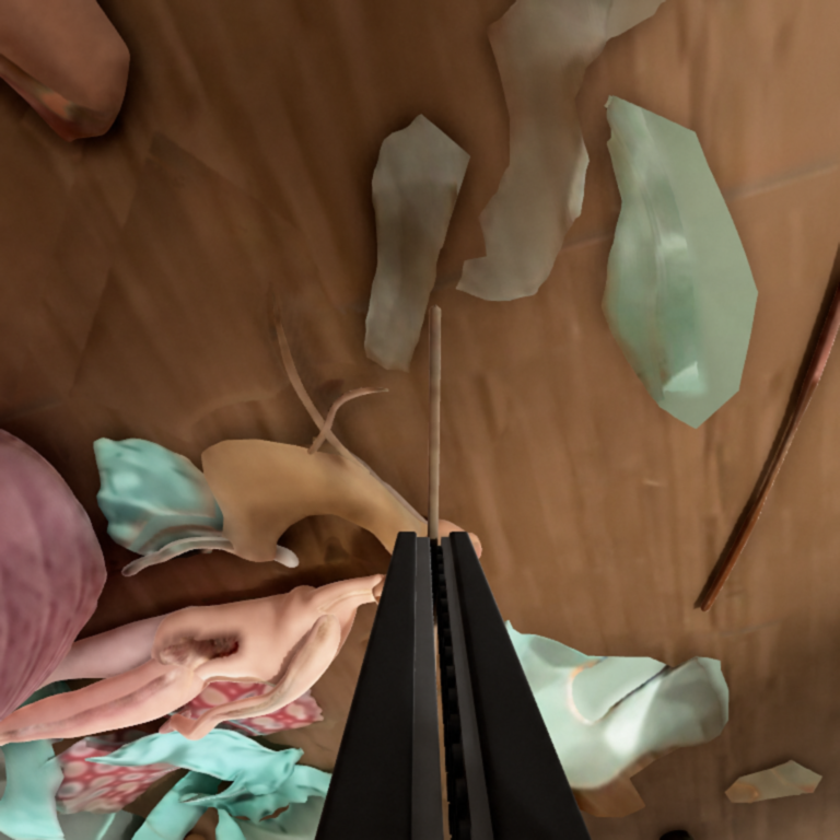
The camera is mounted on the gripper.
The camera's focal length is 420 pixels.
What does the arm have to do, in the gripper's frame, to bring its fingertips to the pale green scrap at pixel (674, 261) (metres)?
right: 0.073 meters, up: 0.078 meters, forward: 0.043 meters
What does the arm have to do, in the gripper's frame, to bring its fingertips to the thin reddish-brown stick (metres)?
right: 0.131 meters, up: 0.044 meters, forward: 0.054 meters
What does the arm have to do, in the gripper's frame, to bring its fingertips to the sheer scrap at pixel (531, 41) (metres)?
right: 0.026 meters, up: 0.132 meters, forward: 0.038 meters
